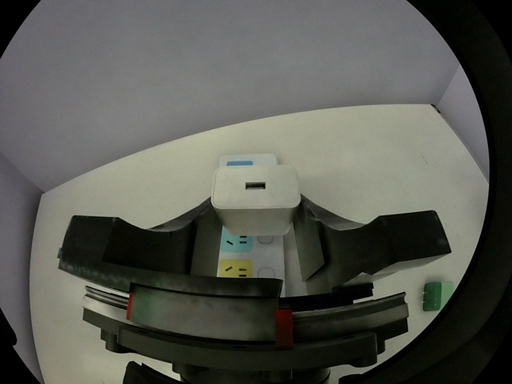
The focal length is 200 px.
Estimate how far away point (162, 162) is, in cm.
30.5
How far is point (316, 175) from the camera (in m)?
0.280
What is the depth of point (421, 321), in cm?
16.3
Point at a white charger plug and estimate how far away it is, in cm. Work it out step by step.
Location: (261, 195)
Edge pixels: (211, 201), (300, 199)
Span in pixels = sqrt((300 - 211)^2 + (201 - 199)^2) = 89 px
True span: about 5.4 cm
Depth = focal length * true span / span in pixels = 200 * 5.4 / 89 = 12.1 cm
